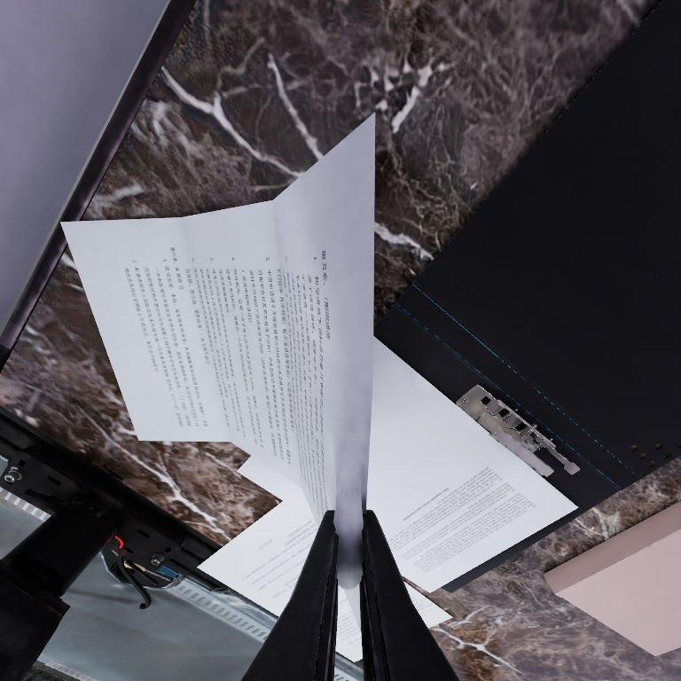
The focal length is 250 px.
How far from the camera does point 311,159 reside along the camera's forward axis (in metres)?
0.177

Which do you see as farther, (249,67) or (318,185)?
(249,67)

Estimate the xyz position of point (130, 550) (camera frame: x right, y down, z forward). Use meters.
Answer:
(-0.256, 0.256, 0.307)

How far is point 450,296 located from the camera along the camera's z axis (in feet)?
0.654

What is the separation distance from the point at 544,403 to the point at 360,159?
26.4 cm

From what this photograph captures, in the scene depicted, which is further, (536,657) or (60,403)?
(536,657)

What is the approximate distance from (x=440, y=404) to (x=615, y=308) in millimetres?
153

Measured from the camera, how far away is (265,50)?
6.25 inches

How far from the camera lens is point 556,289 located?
19.3 cm

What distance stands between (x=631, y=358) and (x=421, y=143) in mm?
242

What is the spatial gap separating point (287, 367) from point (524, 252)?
19.1 cm

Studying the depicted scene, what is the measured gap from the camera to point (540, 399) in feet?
0.744

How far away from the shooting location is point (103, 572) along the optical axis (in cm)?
34.4

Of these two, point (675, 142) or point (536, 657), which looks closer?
point (675, 142)

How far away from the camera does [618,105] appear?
15.4cm

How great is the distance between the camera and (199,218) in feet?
0.588

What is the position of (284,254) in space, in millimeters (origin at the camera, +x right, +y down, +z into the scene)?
(-31, -47, 138)
